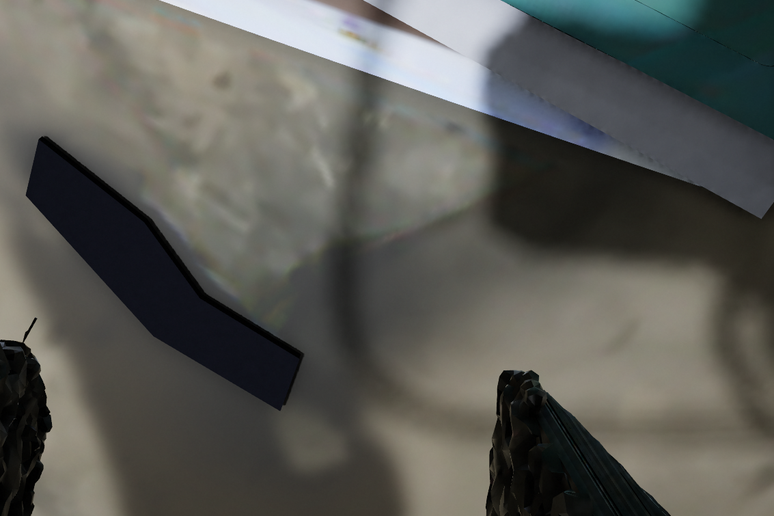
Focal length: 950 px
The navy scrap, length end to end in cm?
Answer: 10.1 centimetres
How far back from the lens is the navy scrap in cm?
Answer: 27.6 centimetres
